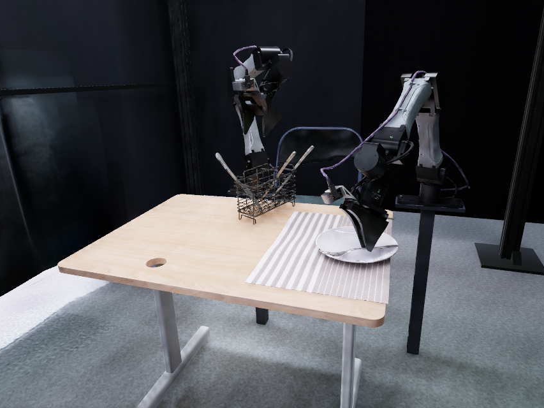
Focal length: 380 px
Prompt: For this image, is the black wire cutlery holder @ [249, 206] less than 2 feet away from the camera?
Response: no

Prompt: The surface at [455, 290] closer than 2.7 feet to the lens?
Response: no

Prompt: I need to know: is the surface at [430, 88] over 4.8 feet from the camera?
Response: no

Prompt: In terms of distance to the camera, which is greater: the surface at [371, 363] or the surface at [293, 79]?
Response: the surface at [293, 79]

